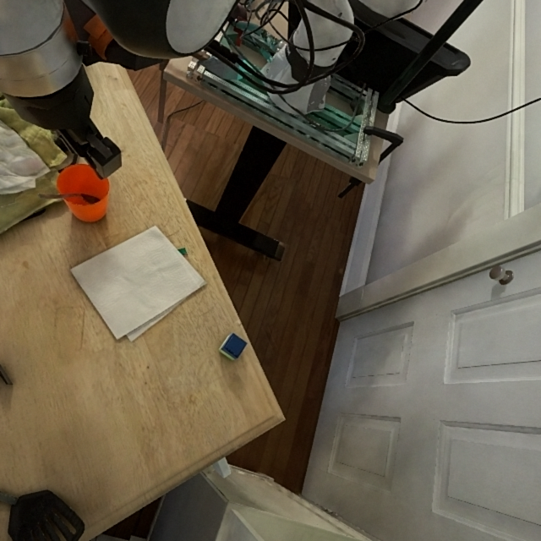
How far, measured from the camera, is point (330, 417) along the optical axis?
1.534 meters

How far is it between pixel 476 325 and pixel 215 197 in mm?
1259

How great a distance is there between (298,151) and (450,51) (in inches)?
43.39

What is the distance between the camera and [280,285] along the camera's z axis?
1.778m

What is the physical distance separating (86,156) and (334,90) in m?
0.844

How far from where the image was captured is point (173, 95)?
6.256ft

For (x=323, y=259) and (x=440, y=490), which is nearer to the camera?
(x=440, y=490)

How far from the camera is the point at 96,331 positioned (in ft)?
2.000

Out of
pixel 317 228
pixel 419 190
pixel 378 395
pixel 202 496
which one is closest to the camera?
pixel 202 496

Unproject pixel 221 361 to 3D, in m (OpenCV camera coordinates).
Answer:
(-0.088, 0.164, 0.662)

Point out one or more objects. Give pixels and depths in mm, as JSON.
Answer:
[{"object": "spatula", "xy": [24, 507], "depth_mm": 509}, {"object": "white paper towel", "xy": [165, 278], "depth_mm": 671}]

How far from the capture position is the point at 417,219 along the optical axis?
5.051 ft

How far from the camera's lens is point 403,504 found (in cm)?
100.3

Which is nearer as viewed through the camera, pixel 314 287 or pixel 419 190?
pixel 419 190

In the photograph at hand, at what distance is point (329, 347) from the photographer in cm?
176.5

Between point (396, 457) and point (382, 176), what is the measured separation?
144.4cm

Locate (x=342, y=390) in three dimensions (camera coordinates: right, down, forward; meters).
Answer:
(0.302, 0.503, 1.532)

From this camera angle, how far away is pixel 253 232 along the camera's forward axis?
1684mm
